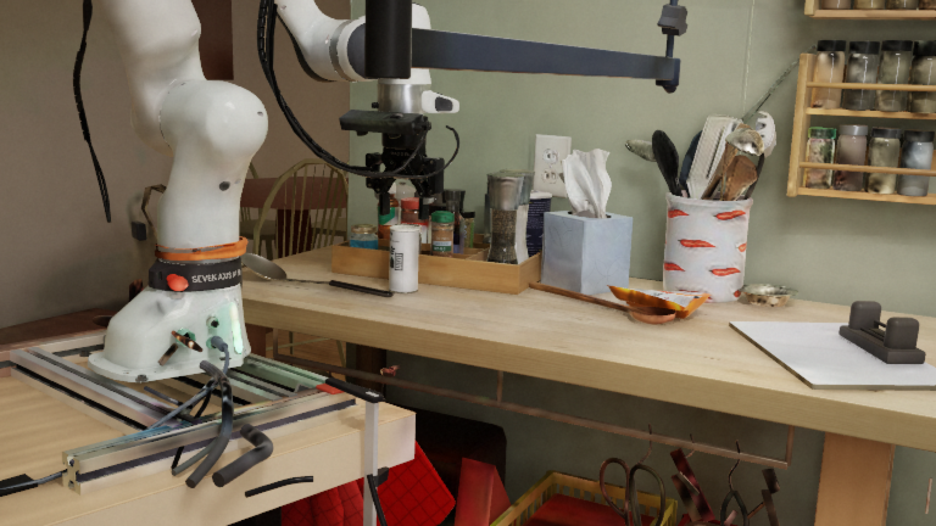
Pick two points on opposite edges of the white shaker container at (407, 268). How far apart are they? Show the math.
Actual span ~ 11.5 cm
Edges: (402, 293), (404, 225)
Apparent span = sqrt((404 - 402)**2 + (293 - 225)**2) = 68 px
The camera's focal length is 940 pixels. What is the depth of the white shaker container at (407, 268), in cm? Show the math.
Depth = focal length * actual span / apparent span = 940 * 11.5 / 68 = 159.0 cm
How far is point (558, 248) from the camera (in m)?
1.64
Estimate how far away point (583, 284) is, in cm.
160.4
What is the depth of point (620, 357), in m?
1.27
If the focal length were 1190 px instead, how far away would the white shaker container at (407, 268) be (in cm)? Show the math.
Depth = focal length * actual span / apparent span = 1190 * 11.5 / 68 = 201.2 cm
